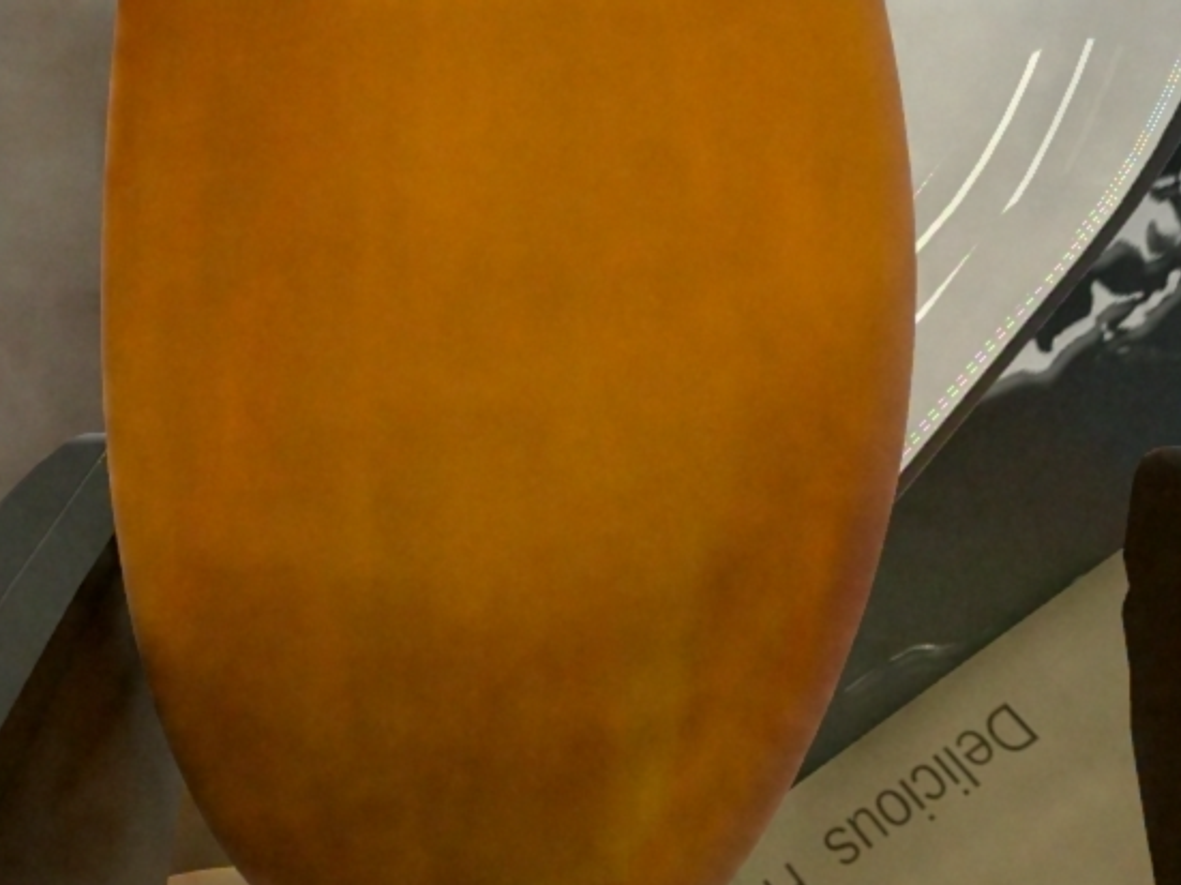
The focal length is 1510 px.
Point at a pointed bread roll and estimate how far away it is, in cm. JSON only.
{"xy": [468, 296], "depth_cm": 7.4}
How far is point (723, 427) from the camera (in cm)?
8.3
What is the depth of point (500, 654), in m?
0.085
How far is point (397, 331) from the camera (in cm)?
7.5
